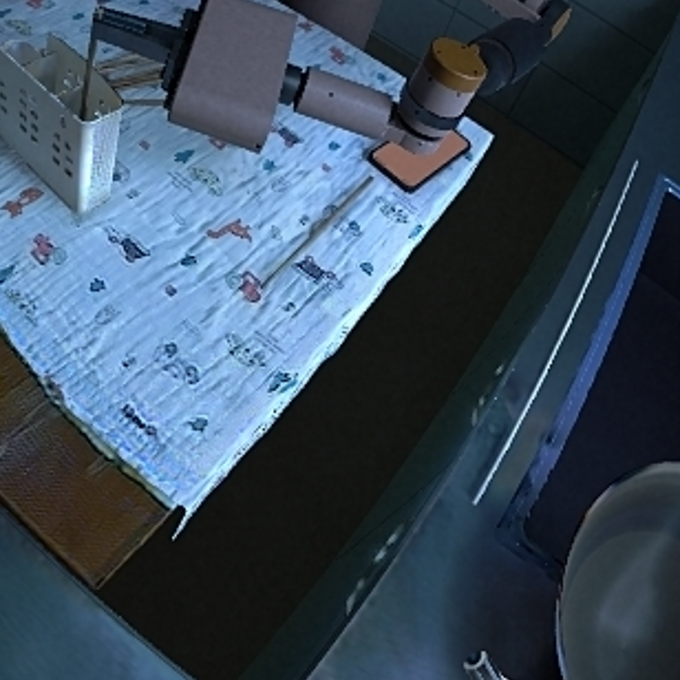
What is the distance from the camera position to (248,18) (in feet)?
1.980

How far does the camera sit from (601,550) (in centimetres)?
70.8

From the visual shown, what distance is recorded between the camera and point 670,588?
73.6 cm

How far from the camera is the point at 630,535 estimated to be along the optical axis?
28.47 inches

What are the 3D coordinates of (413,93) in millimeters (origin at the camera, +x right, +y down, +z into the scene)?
(66, -206, 612)

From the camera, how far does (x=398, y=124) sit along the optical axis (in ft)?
2.096

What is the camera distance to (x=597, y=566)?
2.333 feet

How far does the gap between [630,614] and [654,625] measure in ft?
0.108

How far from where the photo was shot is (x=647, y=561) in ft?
2.416

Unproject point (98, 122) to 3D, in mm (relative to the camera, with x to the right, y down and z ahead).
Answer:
(-232, -207, 675)

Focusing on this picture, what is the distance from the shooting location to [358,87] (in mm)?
624
